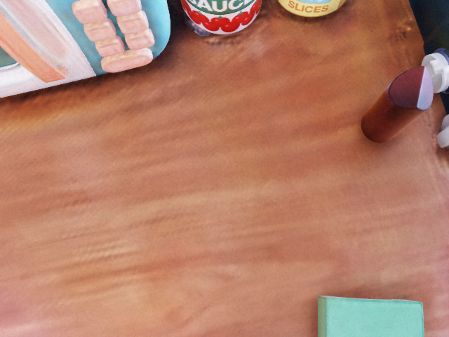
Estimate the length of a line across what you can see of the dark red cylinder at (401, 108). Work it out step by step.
True span ≈ 2.8 cm
Edge pixels: (385, 89), (412, 122)
Span in pixels = √((412 - 385)² + (122 - 89)²) = 43 px
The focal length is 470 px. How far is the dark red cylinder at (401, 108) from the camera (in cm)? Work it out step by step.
Distance from the camera = focal length · true span / span in pixels = 470 · 2.8 / 43 = 30.6 cm
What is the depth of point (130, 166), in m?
0.352
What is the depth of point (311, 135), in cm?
35.6
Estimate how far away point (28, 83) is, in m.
0.347
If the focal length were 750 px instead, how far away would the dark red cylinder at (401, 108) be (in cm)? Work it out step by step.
Distance from the camera = focal length · true span / span in pixels = 750 · 2.8 / 43 = 48.8 cm
